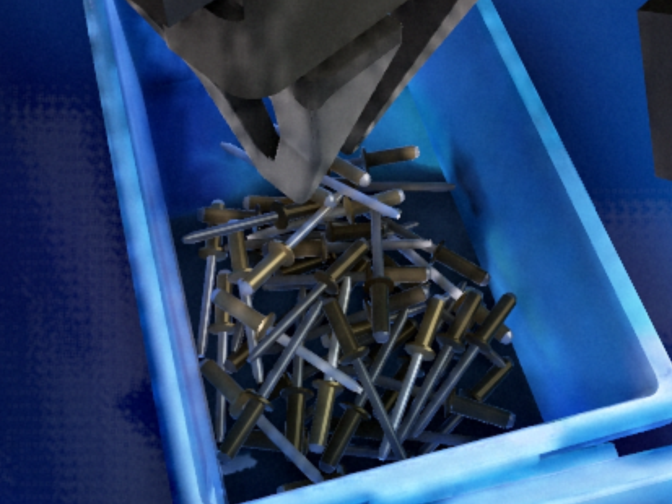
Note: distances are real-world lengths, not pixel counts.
The distance of point <630, 46> from point <20, 334> is about 20 centimeters.
The straight-line distance between point <192, 322> and point <671, 405> is 11 centimeters.
The vector from point <200, 278> to point <111, 286> has a length of 2 centimeters.
The range from the camera to point <671, 405> is 16 centimeters.
The camera is separated from point <503, 415> by 20 centimeters.
